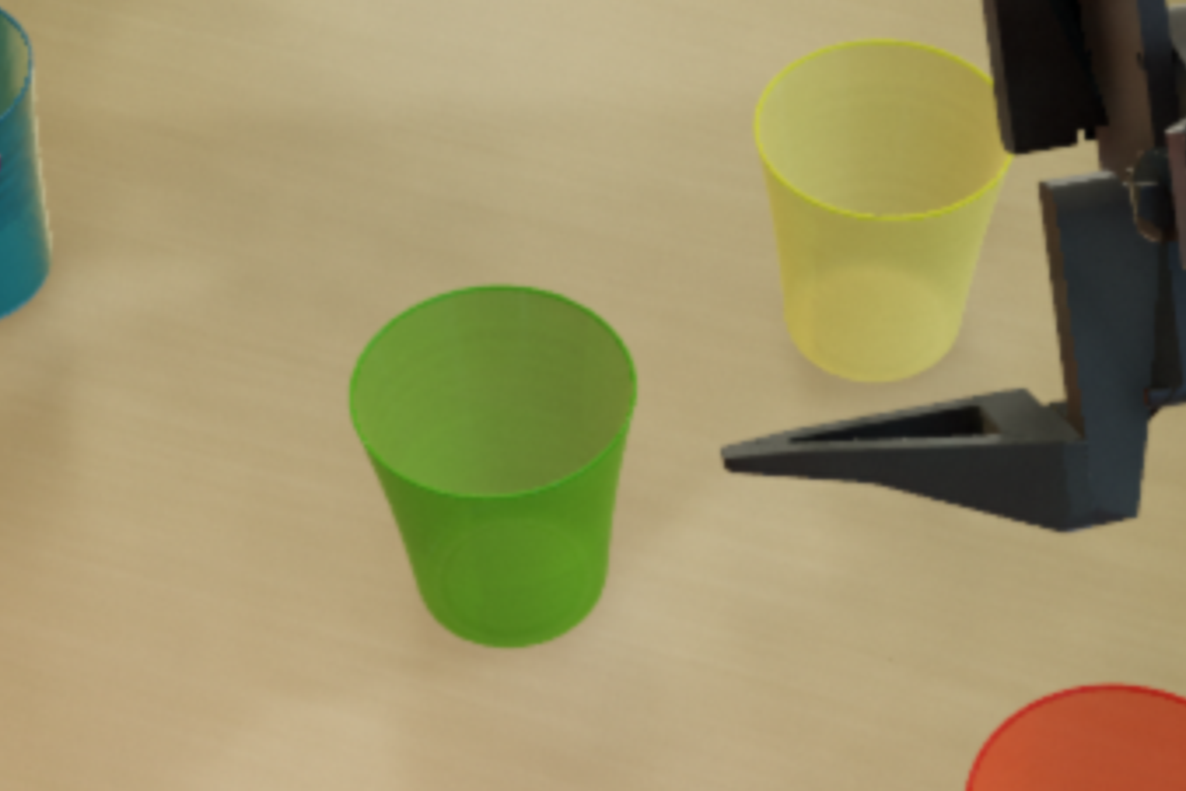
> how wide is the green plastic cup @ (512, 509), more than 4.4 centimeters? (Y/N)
Y.
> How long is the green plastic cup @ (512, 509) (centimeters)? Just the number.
10.2
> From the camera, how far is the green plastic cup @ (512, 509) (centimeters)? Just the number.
66.5
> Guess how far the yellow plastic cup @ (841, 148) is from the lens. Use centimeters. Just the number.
79.2
